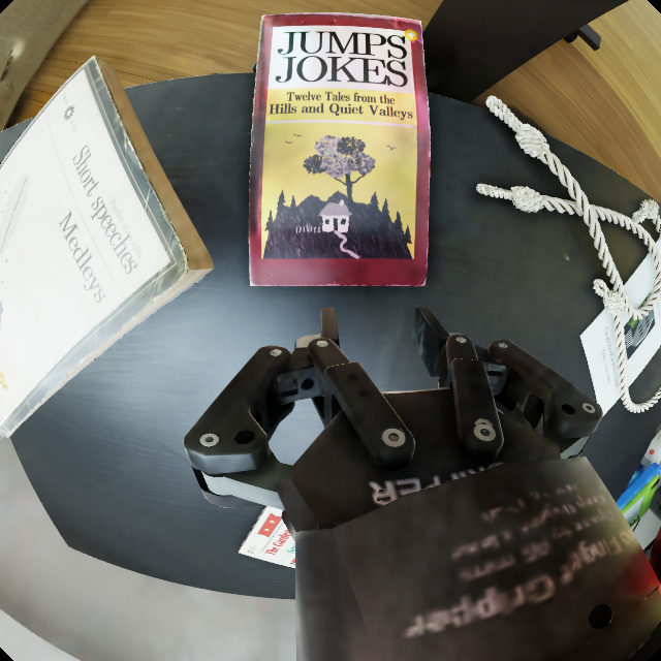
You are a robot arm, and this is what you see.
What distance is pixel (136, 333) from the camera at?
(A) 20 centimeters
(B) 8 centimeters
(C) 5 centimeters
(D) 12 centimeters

A

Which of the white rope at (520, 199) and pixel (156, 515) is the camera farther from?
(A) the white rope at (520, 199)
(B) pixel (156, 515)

B

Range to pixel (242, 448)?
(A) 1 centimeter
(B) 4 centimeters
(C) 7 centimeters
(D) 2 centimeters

C

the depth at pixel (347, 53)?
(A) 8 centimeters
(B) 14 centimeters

B

